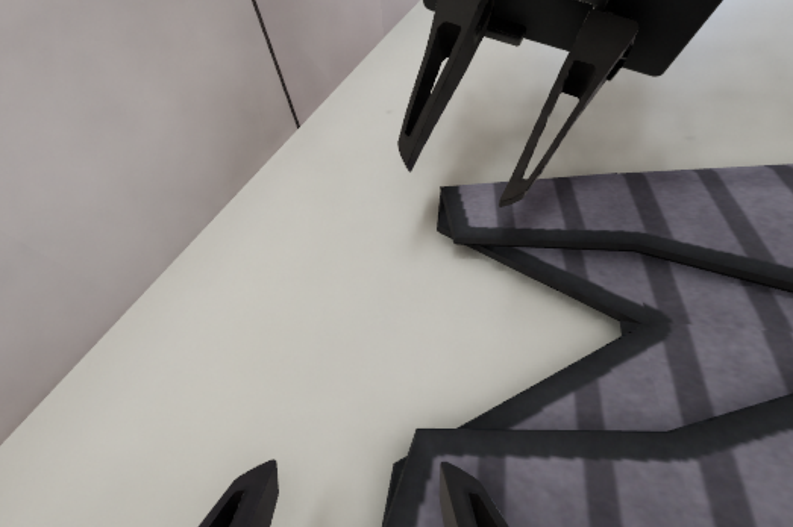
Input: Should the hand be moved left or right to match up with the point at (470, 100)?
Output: Right
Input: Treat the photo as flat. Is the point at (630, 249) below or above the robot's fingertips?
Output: Above
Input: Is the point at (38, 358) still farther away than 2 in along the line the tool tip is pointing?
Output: Yep
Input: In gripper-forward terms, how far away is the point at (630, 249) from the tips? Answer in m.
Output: Around 0.069 m
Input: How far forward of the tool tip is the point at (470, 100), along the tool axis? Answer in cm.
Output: Around 21.1 cm
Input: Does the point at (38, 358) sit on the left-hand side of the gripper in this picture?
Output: Yep
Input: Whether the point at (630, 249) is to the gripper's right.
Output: Yep
